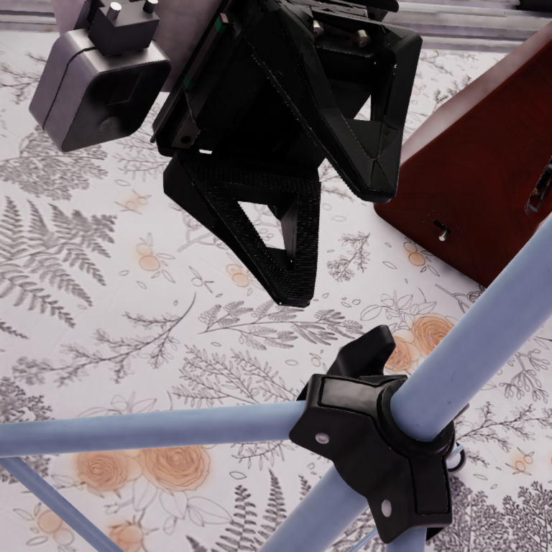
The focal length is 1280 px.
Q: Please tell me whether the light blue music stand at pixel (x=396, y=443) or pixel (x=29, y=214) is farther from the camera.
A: pixel (x=29, y=214)
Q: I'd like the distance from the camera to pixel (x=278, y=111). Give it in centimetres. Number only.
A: 51.8
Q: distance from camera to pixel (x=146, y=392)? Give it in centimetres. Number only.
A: 68.7
